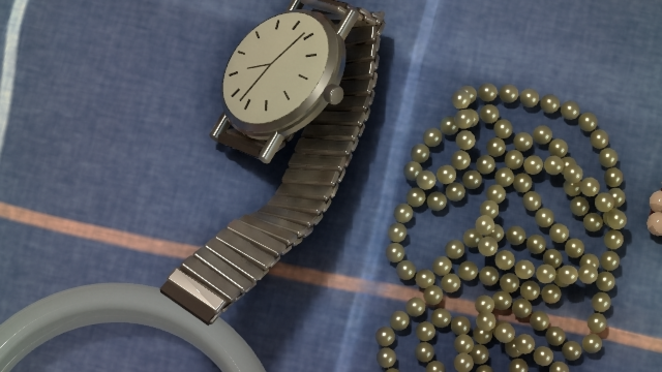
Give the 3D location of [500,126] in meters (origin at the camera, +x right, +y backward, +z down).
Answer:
(0.039, -0.533, -0.014)

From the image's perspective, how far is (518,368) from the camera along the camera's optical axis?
20.30 inches

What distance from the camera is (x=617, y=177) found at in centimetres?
53.0

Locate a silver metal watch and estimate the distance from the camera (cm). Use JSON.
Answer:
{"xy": [297, 67], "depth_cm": 51.8}

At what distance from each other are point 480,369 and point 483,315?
1.2cm

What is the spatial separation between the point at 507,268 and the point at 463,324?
0.016 meters

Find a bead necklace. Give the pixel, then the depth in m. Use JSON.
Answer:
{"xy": [512, 344], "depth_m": 0.517}

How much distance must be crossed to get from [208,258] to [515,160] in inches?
3.21

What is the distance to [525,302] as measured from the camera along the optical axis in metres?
0.521

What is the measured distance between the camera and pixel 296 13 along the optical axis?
0.528 metres

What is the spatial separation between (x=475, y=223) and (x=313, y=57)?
0.053 metres

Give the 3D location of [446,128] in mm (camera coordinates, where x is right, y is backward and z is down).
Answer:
(27, -533, -13)

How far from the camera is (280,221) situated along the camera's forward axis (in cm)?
50.8

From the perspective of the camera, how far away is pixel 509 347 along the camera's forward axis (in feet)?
1.697

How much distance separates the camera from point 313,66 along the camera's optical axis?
0.516 metres

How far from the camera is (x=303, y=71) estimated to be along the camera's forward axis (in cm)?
51.7
